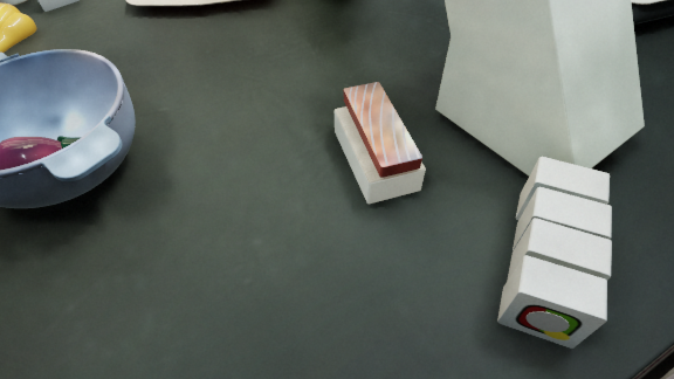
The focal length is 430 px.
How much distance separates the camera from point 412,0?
0.435 metres

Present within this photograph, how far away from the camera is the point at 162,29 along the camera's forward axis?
40.9 cm

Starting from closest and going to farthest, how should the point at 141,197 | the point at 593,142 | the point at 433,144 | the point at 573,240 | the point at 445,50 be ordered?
the point at 573,240
the point at 593,142
the point at 141,197
the point at 433,144
the point at 445,50

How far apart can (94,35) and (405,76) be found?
0.298 m

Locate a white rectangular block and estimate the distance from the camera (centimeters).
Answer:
(593, 190), 23.3 centimeters

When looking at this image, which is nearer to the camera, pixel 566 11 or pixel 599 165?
pixel 566 11

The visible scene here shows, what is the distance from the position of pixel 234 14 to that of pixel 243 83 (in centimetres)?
11.3

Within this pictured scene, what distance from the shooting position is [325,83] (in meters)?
0.353

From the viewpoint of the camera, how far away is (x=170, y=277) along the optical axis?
0.243m

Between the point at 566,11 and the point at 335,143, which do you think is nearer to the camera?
the point at 566,11

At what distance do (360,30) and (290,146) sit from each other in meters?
0.160

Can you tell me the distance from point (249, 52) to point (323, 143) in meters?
0.135

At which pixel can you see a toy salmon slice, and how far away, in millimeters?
(389, 150), 256 millimeters

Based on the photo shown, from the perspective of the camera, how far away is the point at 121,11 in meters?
0.432

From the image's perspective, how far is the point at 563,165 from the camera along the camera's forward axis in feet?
0.802

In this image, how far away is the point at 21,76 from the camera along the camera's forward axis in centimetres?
29.7

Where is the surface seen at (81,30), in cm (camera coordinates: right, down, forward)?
(-24.8, -15.4, 41.0)

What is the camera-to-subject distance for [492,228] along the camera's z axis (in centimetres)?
26.2

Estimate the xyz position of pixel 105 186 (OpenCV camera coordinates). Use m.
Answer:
(-0.157, -0.002, 0.286)
